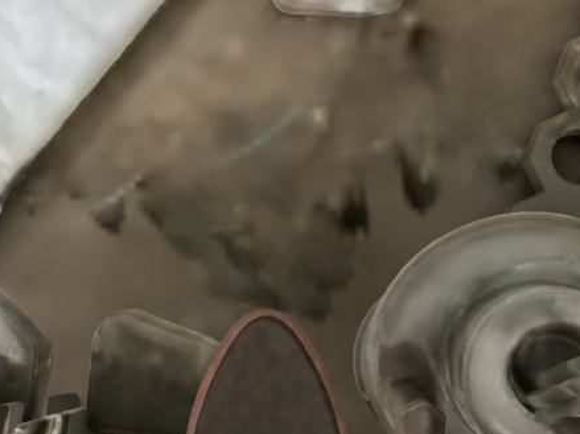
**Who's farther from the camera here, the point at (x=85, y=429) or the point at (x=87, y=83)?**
The point at (x=87, y=83).

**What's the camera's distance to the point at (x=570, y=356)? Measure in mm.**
171 millimeters.

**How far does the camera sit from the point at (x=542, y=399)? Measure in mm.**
155 millimeters.

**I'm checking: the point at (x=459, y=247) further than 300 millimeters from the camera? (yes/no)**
No.

